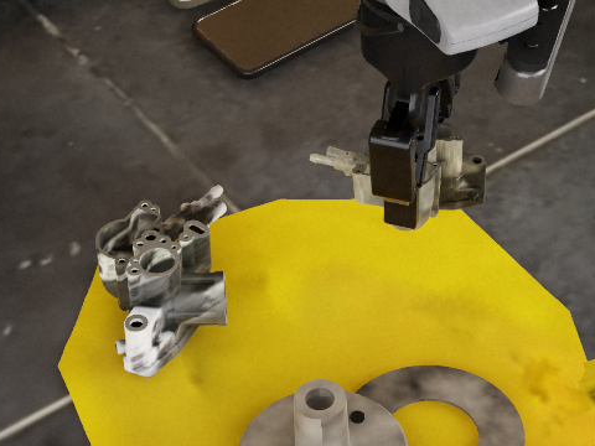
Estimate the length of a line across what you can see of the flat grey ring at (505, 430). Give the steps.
Real span ~ 10.0 cm
Edge pixels: (380, 375), (522, 426)
Apparent span = sqrt((522 - 380)**2 + (426 - 375)**2) = 151 px
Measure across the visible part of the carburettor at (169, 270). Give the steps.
Real span ~ 9.9 cm
Edge pixels: (155, 204), (185, 345)
Apparent span = sqrt((185 - 155)**2 + (345 - 204)**2) = 144 px
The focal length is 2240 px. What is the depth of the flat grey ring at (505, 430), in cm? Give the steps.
Distance = focal length * real span / apparent span = 2240 * 10.0 / 151 = 148.3 cm
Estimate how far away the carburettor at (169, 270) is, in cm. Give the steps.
Distance = focal length * real span / apparent span = 2240 * 9.9 / 144 = 154.0 cm
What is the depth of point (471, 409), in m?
1.44
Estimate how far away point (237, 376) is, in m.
1.46
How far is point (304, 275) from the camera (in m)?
1.53
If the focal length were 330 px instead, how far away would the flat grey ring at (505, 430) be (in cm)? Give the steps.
Distance = focal length * real span / apparent span = 330 * 10.0 / 151 = 21.9 cm
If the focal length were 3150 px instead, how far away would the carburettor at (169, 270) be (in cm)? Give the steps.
Distance = focal length * real span / apparent span = 3150 * 9.9 / 144 = 216.6 cm
